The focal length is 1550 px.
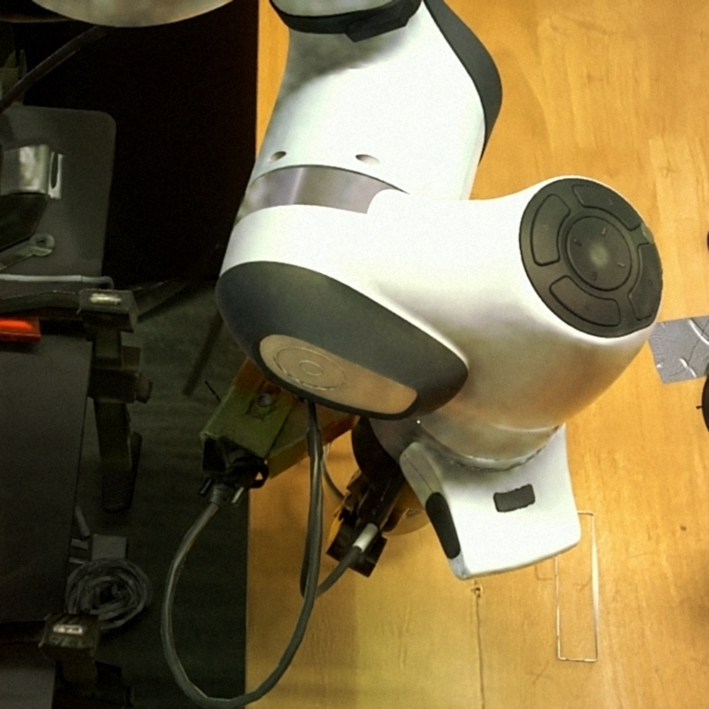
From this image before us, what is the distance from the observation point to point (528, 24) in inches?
47.94

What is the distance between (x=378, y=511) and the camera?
2.454ft

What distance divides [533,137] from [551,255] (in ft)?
1.893

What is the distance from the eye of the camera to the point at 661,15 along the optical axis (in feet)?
4.054

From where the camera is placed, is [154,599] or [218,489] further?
[154,599]

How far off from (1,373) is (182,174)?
2.795 feet

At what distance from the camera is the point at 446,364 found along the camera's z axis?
631 millimetres

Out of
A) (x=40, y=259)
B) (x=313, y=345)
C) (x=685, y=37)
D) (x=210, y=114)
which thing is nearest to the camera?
(x=313, y=345)

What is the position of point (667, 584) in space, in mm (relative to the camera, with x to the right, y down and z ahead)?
(200, 147, 990)

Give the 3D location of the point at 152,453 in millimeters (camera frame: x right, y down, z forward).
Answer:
(-254, 125, 1952)

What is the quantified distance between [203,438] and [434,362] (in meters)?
0.153

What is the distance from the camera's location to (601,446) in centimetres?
103.6

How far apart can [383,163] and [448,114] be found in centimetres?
4.5

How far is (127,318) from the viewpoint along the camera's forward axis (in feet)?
3.373

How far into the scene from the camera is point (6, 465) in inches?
39.72

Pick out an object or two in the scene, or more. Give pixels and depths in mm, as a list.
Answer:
- spanner [11, 259]: 1085 mm

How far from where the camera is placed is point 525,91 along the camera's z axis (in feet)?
3.882

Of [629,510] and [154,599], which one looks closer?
[629,510]
